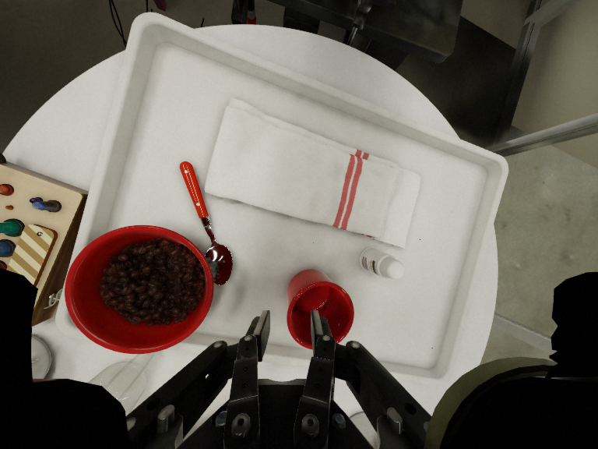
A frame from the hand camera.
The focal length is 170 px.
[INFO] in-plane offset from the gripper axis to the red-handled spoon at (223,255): 114 mm to the left, then 37 mm up
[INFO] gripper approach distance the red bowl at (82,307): 46 mm
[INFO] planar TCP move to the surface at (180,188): 175 mm to the left, then 143 mm up
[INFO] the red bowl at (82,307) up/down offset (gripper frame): 12 mm down
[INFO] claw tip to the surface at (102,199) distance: 296 mm
